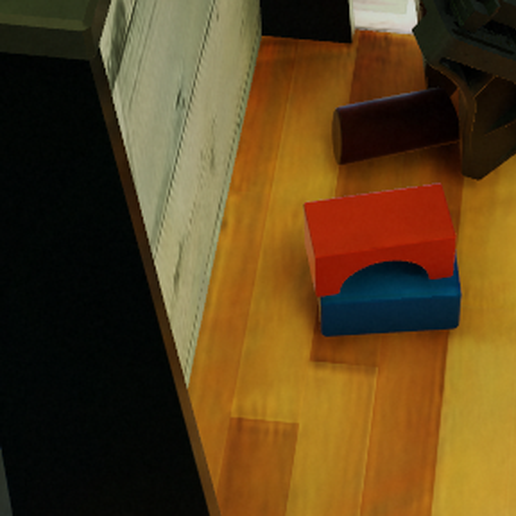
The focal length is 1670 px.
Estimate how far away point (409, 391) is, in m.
0.73
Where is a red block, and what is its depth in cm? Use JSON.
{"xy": [384, 217], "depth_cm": 70.6}
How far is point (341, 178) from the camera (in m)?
0.79
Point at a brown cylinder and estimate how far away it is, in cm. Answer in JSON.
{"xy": [421, 119], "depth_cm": 78.4}
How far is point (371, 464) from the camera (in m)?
0.70
